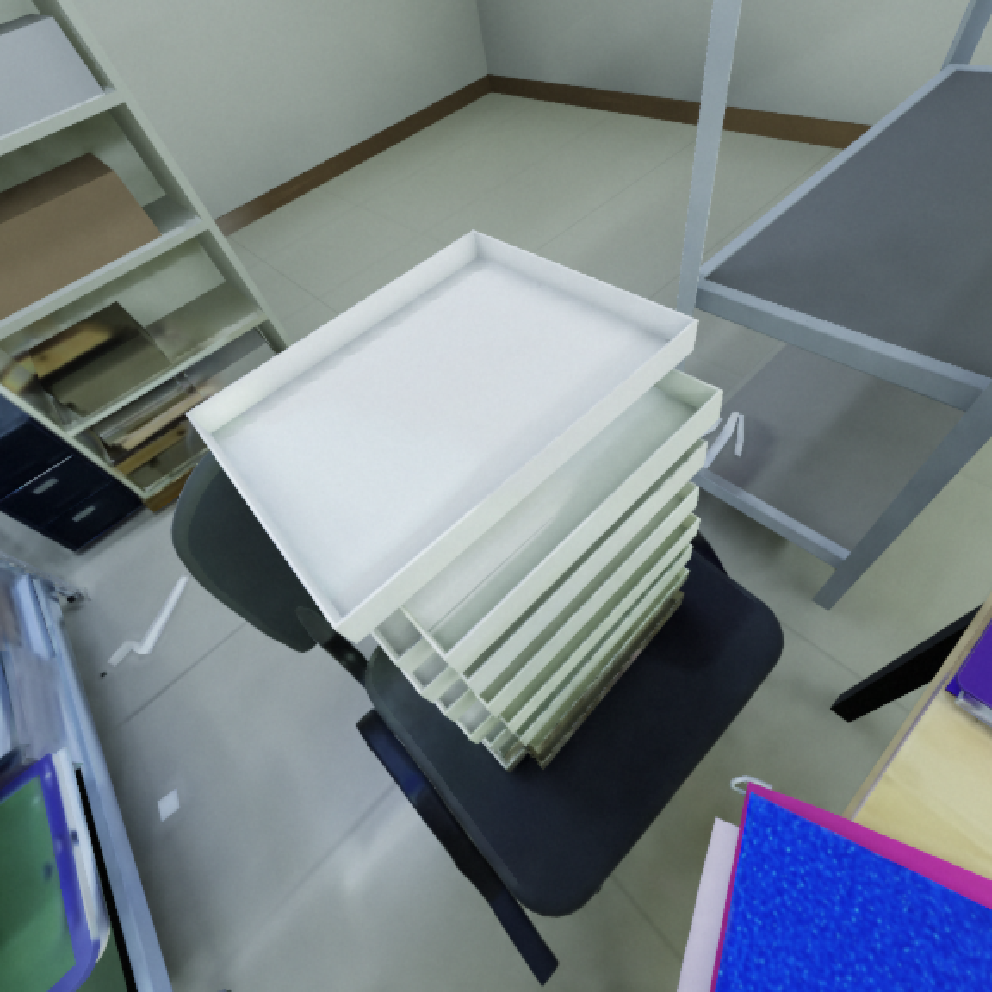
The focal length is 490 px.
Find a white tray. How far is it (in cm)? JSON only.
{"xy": [341, 422], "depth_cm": 38.3}
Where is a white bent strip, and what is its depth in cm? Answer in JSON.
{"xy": [183, 581], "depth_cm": 139.4}
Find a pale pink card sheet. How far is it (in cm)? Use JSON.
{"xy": [713, 877], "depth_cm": 29.1}
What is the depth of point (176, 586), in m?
1.388
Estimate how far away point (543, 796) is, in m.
0.557
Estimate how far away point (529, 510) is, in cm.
33.8
